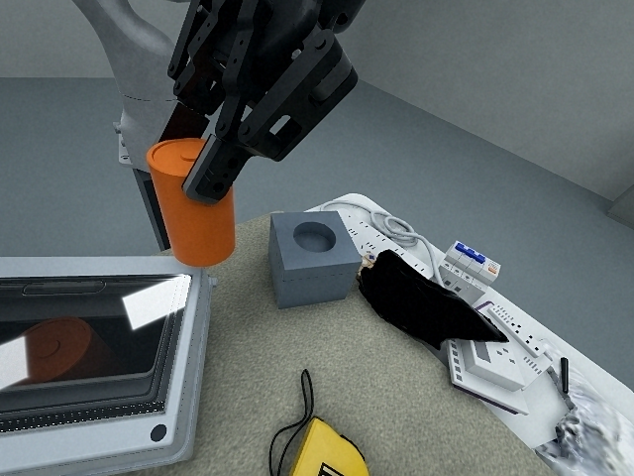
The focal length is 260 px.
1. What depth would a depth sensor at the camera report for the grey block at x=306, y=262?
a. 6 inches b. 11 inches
b.
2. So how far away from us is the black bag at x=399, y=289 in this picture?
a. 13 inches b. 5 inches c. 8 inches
a.
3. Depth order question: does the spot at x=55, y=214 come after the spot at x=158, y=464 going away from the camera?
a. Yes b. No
a.
